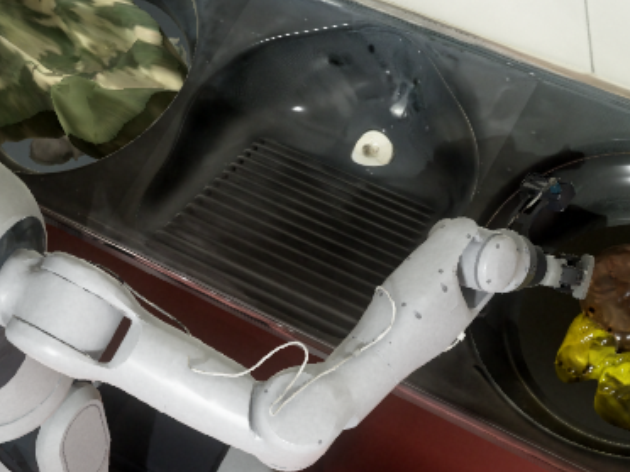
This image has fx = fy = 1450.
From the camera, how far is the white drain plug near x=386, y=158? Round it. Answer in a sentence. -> Its depth is about 7 feet.
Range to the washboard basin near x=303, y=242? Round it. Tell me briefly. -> About 7 feet.
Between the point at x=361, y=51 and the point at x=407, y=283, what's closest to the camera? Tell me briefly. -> Should be the point at x=407, y=283.
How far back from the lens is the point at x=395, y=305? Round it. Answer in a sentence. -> I'd say 6 feet.
